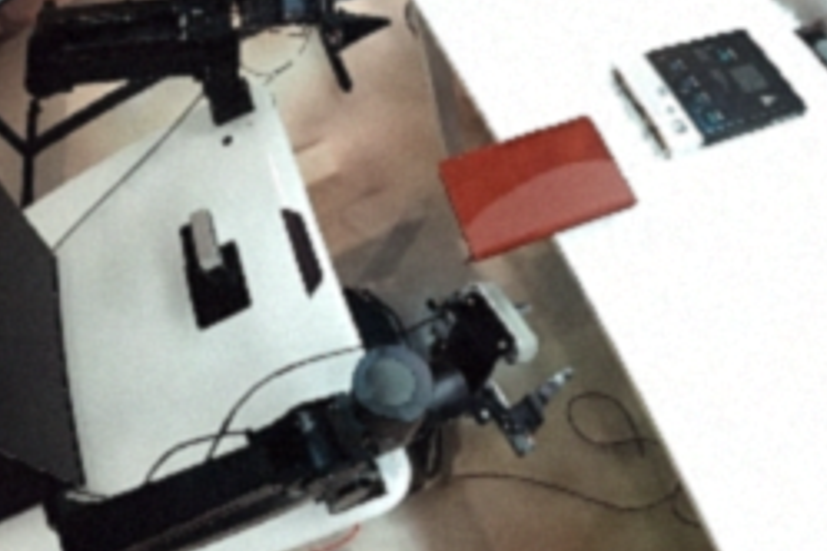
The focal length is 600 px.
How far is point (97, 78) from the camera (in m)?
0.677
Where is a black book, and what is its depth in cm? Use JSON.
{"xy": [738, 101], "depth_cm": 77.2}
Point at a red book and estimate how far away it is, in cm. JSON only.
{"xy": [552, 177], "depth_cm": 74.3}
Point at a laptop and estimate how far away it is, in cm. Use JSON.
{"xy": [4, 270], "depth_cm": 57.7}
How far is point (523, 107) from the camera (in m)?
0.815
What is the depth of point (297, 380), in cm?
68.2
